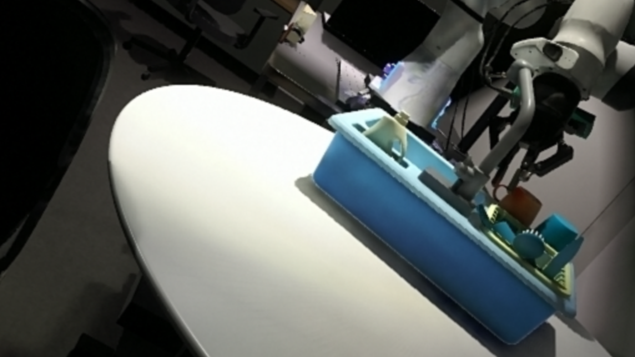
Which is nearer in depth, the surface at x=604, y=232 or the yellow green dish rack near x=524, y=264?
A. the yellow green dish rack near x=524, y=264 B. the surface at x=604, y=232
Answer: A. the yellow green dish rack near x=524, y=264
which is nearer, the surface at x=240, y=356 or the blue toy sink near x=437, y=190
A. the blue toy sink near x=437, y=190 B. the surface at x=240, y=356
Answer: B. the surface at x=240, y=356
Where along the depth axis is the surface at x=96, y=34, counting from the camera?
A. 97.3 cm B. 37.4 cm C. 23.2 cm D. 60.3 cm
Answer: D. 60.3 cm
From the camera, how far is the surface at x=160, y=273?
A. 58.0 cm B. 117.8 cm C. 28.6 cm D. 239.3 cm
Answer: A. 58.0 cm
Please determine how far apart the surface at x=570, y=21 and the blue toy sink near x=437, y=190 are.
A. 36.2 cm B. 22.3 cm
Answer: A. 36.2 cm
How far are the yellow green dish rack near x=524, y=264 and the surface at x=604, y=232 from each other?
A. 168.5 cm B. 81.1 cm
Answer: A. 168.5 cm
Depth of the surface at x=570, y=21 from the viewer?
A. 30.5 cm B. 107.0 cm C. 57.1 cm D. 16.3 cm
Answer: B. 107.0 cm
